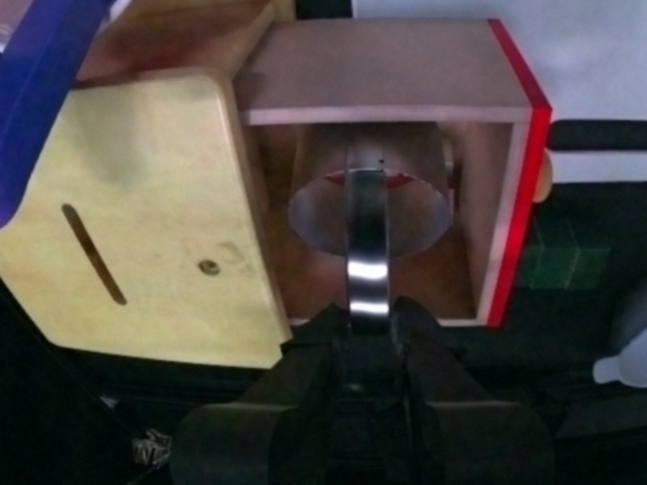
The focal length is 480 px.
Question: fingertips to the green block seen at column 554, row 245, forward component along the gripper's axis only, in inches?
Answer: 4.5 inches

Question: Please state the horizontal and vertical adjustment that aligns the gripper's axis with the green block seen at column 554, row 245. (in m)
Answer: Right 0.100 meters / down 0.032 meters

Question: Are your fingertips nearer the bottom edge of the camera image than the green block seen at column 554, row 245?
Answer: Yes

